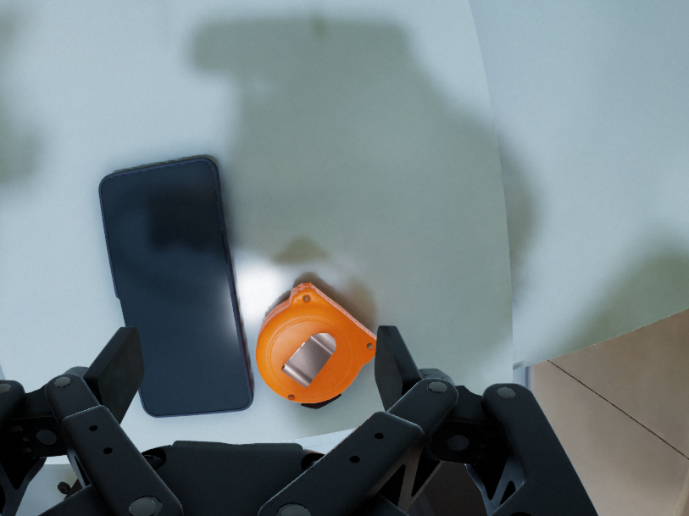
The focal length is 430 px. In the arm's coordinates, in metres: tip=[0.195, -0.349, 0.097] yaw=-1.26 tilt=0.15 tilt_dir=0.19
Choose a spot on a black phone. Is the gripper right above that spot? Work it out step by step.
Black phone: pixel (164, 227)
Going straight down, the gripper lands at: (268, 277)
Error right in the picture ~ -0.065 m
Error up in the picture ~ 0.034 m
Picture right, in the arm's axes = (cos(yaw), sin(yaw)) = (cos(-1.26), sin(-1.26)) = (0.306, -0.952)
Picture up, in the arm's axes = (-sin(yaw), cos(yaw)) = (0.952, 0.306)
Move = error right * picture right + error up * picture up = -0.065 * (0.306, -0.952) + 0.034 * (0.952, 0.306) = (0.012, 0.072) m
New position = tip + move = (0.195, -0.349) + (0.012, 0.072) = (0.207, -0.277) m
Distance to move = sqrt(0.012**2 + 0.072**2) = 0.073 m
Lined up (within 0.02 m)? 0.073 >= 0.02, so no
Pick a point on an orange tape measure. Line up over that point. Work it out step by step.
Orange tape measure: pixel (304, 346)
Going straight down, the gripper lands at: (268, 277)
Error right in the picture ~ 0.021 m
Error up in the picture ~ -0.036 m
Picture right, in the arm's axes = (cos(yaw), sin(yaw)) = (cos(-1.26), sin(-1.26)) = (0.306, -0.952)
Picture up, in the arm's axes = (-sin(yaw), cos(yaw)) = (0.952, 0.306)
Move = error right * picture right + error up * picture up = 0.021 * (0.306, -0.952) + (-0.036) * (0.952, 0.306) = (-0.028, -0.031) m
New position = tip + move = (0.195, -0.349) + (-0.028, -0.031) = (0.167, -0.380) m
Distance to move = sqrt((-0.028)**2 + (-0.031)**2) = 0.042 m
Already lined up (within 0.02 m)? 0.042 >= 0.02, so no
